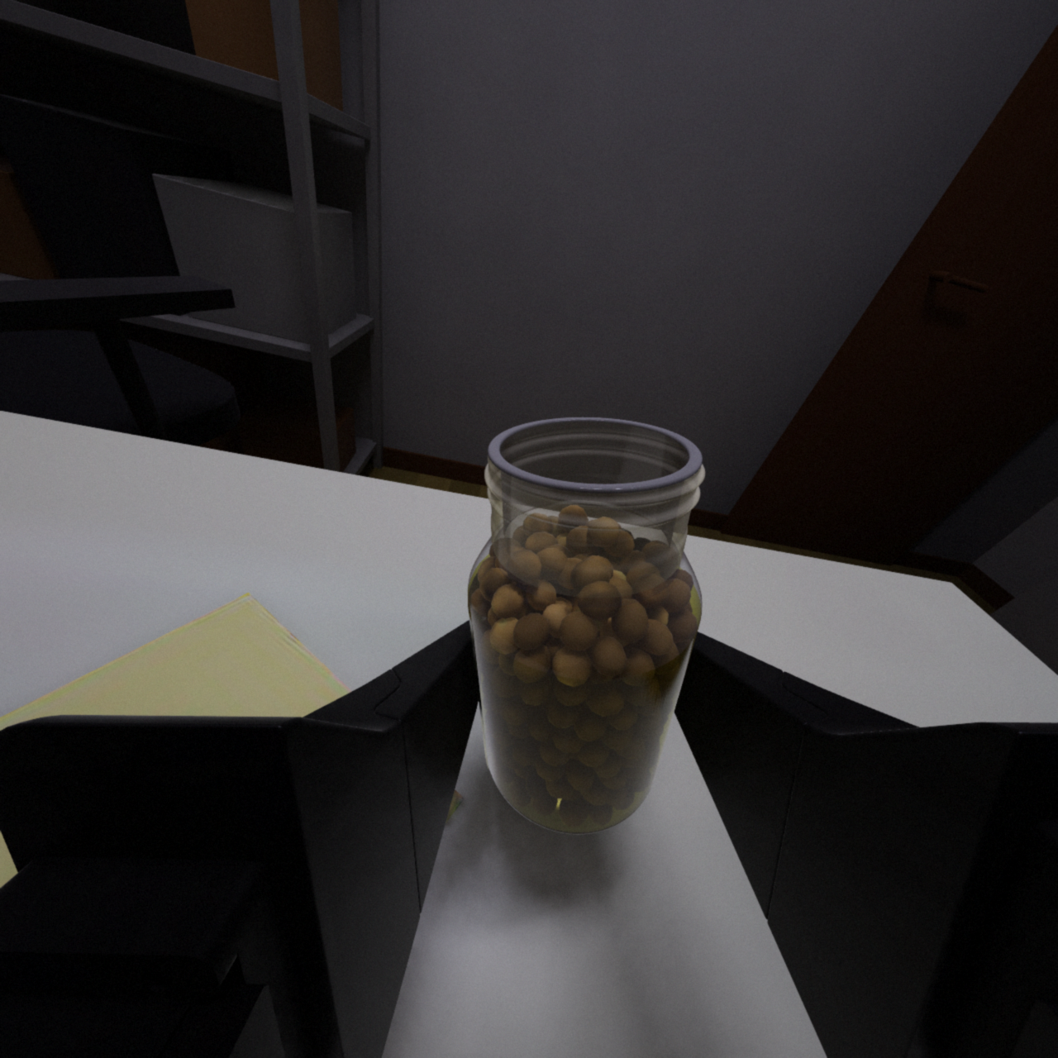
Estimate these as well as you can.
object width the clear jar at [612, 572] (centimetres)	4
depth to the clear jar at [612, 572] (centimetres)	6
